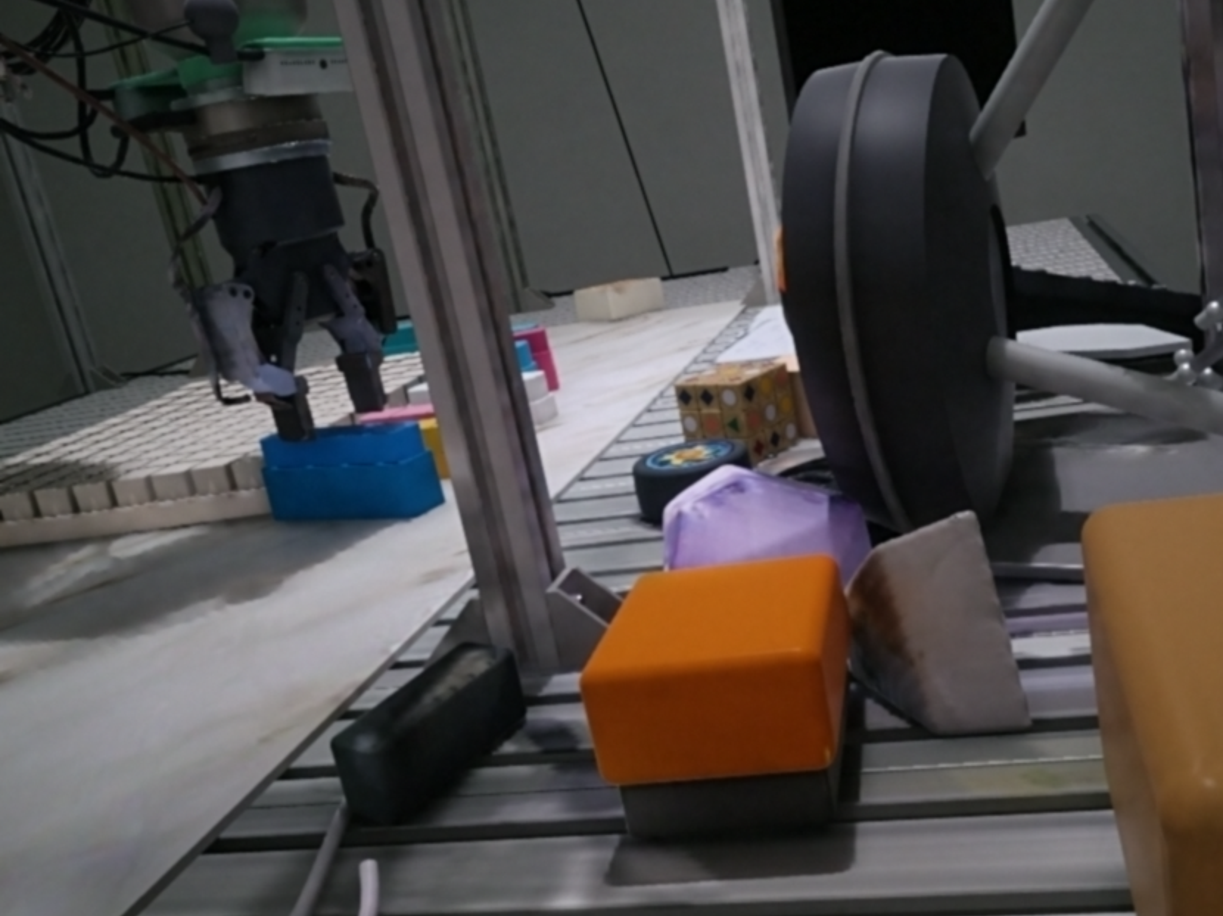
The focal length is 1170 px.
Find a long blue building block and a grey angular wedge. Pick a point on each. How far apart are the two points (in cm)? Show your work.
Long blue building block: at (366, 469), depth ~ 74.5 cm
Grey angular wedge: at (926, 591), depth ~ 39.6 cm
Gap across the image ~ 30.8 cm
Depth gap = 74.5 - 39.6 = 34.9 cm
Straight-line distance = sqrt(gap across the image**2 + depth gap**2) = sqrt(30.8**2 + 34.9**2) = 46.5 cm
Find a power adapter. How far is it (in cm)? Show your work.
Pixel: (435, 734)
Edge pixels: (344, 794), (516, 667)
Span in pixels = sqrt((516 - 344)**2 + (794 - 667)**2) = 214 px
Physical span ~ 7.7 cm
Depth = focal length * physical span / span in pixels = 1170 * 7.7 / 214 = 42.1 cm
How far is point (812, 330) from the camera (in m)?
0.479
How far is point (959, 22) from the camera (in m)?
1.632
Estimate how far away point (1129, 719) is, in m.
0.234
